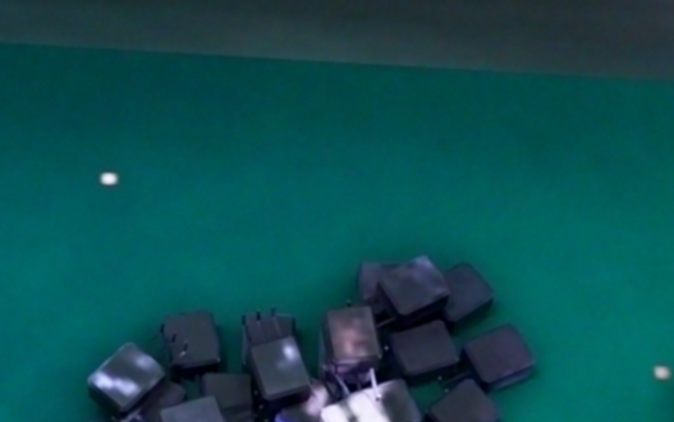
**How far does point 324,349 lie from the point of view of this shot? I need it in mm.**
275 mm

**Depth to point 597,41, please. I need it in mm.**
323 mm

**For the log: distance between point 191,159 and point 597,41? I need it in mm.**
82 mm

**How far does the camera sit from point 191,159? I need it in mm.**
300 mm

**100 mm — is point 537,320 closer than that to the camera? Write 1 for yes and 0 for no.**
0

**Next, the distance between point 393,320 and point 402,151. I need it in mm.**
40 mm

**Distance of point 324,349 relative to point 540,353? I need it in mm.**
38 mm

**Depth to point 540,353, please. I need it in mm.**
285 mm

